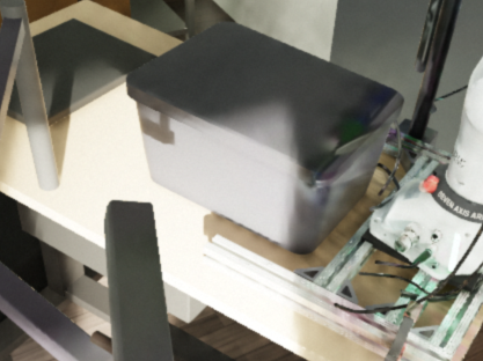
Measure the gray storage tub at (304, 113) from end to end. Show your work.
Real span ≈ 43.9 cm
Edges: (127, 75), (370, 182)
Apparent span = √((370 - 127)² + (182 - 75)²) = 266 px
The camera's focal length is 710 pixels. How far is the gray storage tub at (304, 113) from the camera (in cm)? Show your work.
Distance = focal length × real span / apparent span = 710 × 43.9 / 266 = 117.2 cm
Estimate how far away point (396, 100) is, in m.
1.205
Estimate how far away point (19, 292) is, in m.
0.618
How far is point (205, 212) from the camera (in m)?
1.235
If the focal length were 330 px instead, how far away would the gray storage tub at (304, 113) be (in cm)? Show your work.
Distance = focal length × real span / apparent span = 330 × 43.9 / 266 = 54.5 cm
